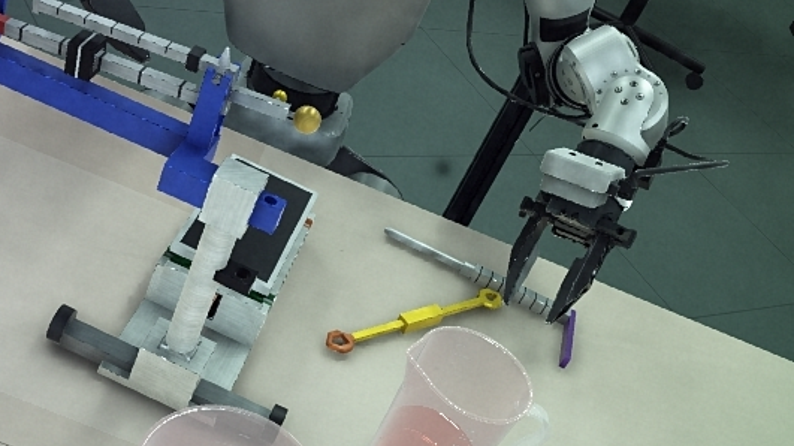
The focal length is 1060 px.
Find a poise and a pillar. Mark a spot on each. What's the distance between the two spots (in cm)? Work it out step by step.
Poise: at (79, 48), depth ~ 57.9 cm
Pillar: at (222, 195), depth ~ 56.9 cm
Gap in the image plane ~ 11.3 cm
Depth gap = 57.9 - 56.9 = 1.0 cm
Total distance = sqrt(gap in the image plane**2 + depth gap**2) = sqrt(11.3**2 + 1.0**2) = 11.3 cm
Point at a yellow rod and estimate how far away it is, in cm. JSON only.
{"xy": [422, 316], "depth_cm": 79.9}
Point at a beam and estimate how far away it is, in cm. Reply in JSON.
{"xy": [277, 107], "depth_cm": 57.5}
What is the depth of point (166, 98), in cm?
108.6
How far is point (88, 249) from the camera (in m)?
0.744
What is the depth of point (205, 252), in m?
0.595
